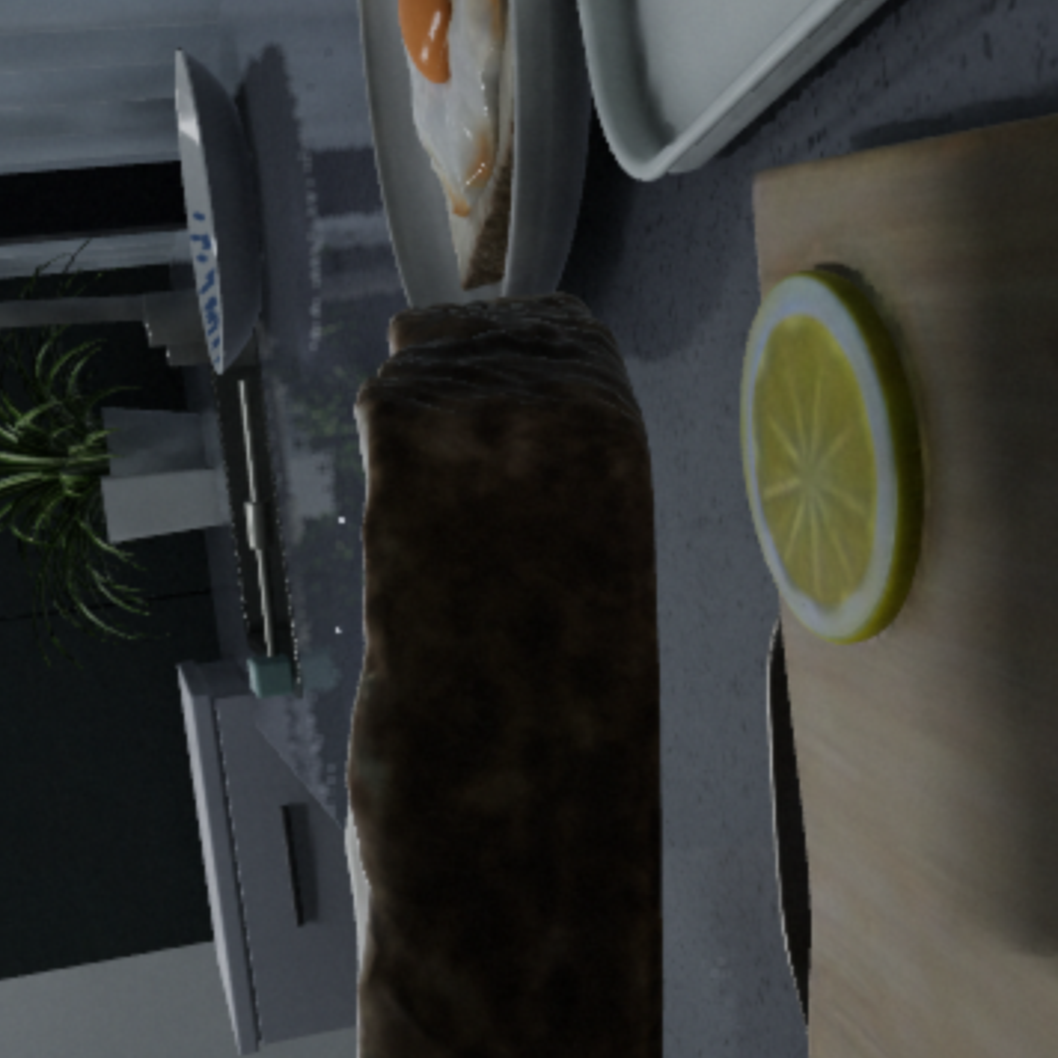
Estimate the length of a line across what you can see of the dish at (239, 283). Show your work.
Actual size ≈ 21.0 cm
Edge pixels: (203, 65), (238, 353)
Apparent size = √((238 − 203)² + (353 − 65)²) = 290 px
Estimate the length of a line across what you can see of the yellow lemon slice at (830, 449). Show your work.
Actual size ≈ 5.7 cm
Edge pixels: (811, 271), (852, 644)
Apparent size = √((852 − 811)² + (644 − 271)²) = 375 px
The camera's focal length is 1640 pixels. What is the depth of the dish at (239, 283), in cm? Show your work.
Depth = focal length × actual size ÷ apparent size = 1640 × 21.0 ÷ 290 = 118.8 cm
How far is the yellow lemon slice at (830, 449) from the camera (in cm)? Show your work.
Depth = focal length × actual size ÷ apparent size = 1640 × 5.7 ÷ 375 = 24.9 cm
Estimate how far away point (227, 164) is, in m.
1.173
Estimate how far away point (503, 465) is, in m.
0.099
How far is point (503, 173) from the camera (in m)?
0.428
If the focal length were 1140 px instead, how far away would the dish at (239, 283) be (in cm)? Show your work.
Depth = focal length × actual size ÷ apparent size = 1140 × 21.0 ÷ 290 = 82.6 cm
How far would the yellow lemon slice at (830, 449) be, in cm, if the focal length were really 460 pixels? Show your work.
Depth = focal length × actual size ÷ apparent size = 460 × 5.7 ÷ 375 = 7.0 cm
